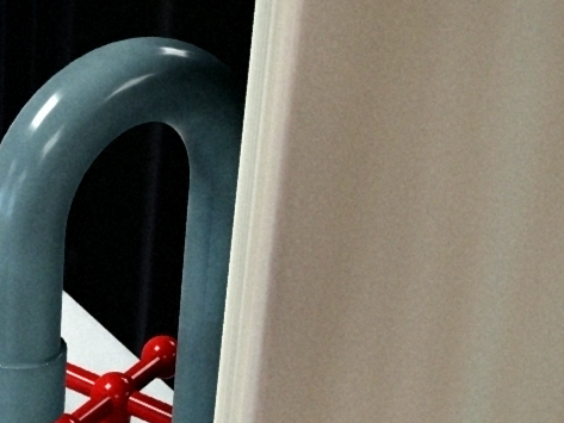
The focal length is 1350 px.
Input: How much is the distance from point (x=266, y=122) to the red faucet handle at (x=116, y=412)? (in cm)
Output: 20.8
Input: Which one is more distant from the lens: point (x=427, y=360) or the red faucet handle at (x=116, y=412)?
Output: red faucet handle at (x=116, y=412)
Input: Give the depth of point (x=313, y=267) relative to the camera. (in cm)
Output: 16.0
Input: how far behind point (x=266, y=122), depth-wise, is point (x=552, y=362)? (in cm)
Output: 4.0
